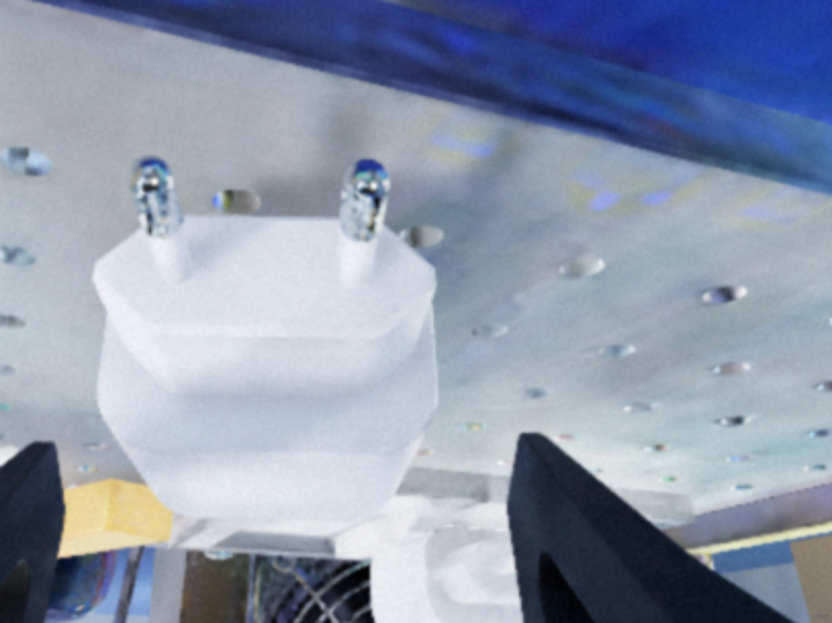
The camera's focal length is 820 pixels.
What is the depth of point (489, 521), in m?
0.24
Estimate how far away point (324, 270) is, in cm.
8.4
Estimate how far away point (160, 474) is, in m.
0.10
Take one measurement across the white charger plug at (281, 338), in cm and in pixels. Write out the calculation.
Real size ≈ 4.0 cm
Edge pixels: (104, 335), (434, 341)
Size in pixels = √((434 − 104)² + (341 − 335)²) = 330 px
